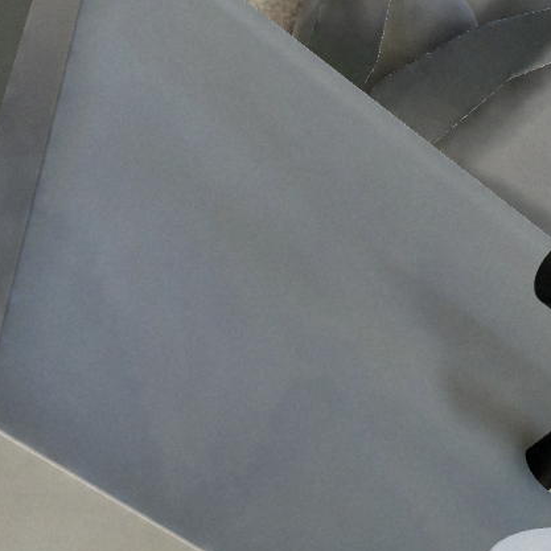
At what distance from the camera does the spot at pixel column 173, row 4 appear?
27.4 centimetres
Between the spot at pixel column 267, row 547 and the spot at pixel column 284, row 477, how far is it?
1.4 centimetres
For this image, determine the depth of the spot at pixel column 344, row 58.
83.7 centimetres
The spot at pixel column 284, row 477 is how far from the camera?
20.6 centimetres
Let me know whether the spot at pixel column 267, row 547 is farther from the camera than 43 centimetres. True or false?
false
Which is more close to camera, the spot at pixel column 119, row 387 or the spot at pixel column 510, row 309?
the spot at pixel column 119, row 387
